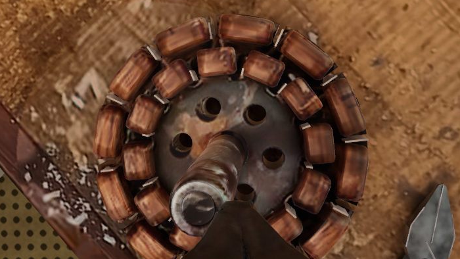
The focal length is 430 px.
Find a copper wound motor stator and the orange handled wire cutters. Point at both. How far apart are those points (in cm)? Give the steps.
Copper wound motor stator: at (305, 188), depth ≈ 18.7 cm
Orange handled wire cutters: at (424, 236), depth ≈ 22.4 cm
Offset in the image plane ≈ 7.8 cm
Depth offset = 22.4 - 18.7 = 3.7 cm
Distance = √(offset in the image plane² + depth offset²) = √(7.8² + 3.7²) = 8.6 cm
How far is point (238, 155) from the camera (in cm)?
16.6
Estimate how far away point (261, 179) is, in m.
0.20
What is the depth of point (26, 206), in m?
0.73
